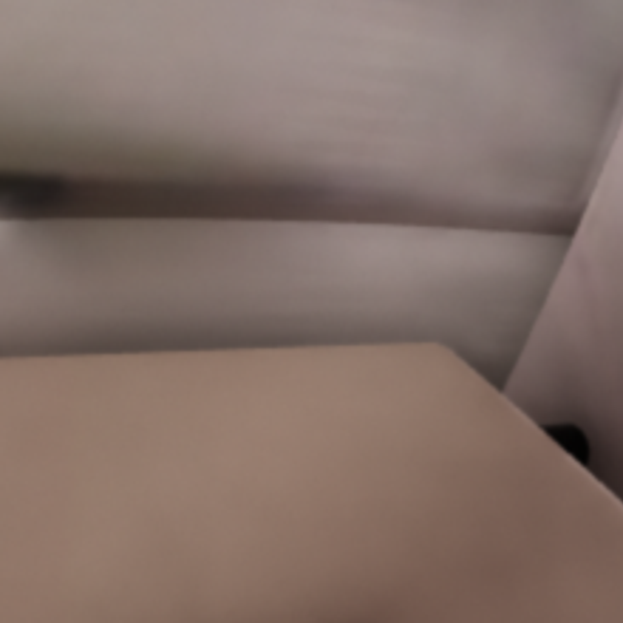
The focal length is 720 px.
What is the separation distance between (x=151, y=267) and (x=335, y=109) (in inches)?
2.22

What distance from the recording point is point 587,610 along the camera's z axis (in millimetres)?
96

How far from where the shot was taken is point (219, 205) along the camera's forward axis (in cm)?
16.1

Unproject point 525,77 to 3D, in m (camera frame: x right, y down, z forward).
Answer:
(0.050, -0.055, 0.157)

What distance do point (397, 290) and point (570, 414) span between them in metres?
0.059

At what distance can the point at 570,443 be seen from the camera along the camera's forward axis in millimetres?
177

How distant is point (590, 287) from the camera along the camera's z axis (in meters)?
0.180

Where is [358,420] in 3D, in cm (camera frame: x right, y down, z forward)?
(0.9, 2.2, 14.2)

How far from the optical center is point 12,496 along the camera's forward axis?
10.3cm

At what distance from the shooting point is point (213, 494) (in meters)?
0.113

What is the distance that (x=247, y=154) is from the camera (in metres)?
0.148

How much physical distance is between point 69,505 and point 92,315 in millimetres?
66

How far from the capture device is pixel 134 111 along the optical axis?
13.4 cm

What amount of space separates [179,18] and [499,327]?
129 mm

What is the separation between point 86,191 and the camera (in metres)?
0.145

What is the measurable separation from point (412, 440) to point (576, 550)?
4.0cm

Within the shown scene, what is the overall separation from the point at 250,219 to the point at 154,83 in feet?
0.166

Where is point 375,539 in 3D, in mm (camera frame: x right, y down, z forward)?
(10, 35, 108)
